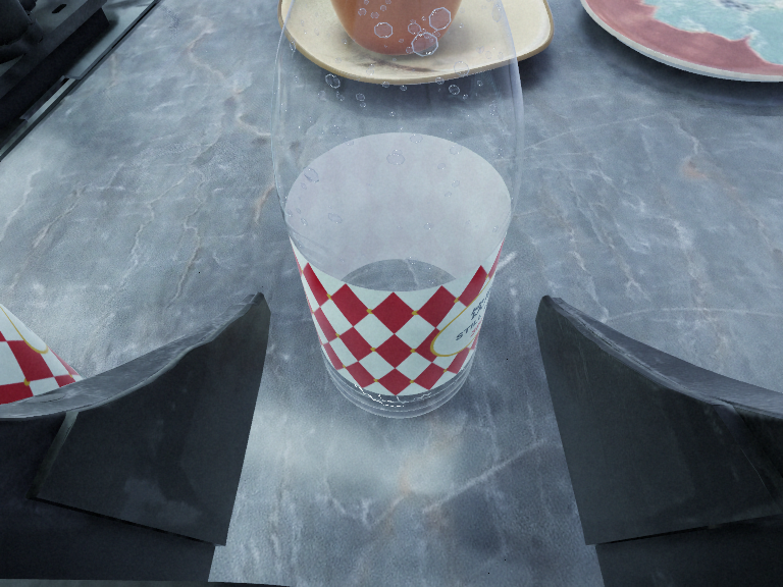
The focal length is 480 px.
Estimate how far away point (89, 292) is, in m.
0.256
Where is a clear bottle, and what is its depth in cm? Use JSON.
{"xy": [400, 334], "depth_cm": 12.8}
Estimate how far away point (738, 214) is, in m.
0.280
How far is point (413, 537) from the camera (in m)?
0.187
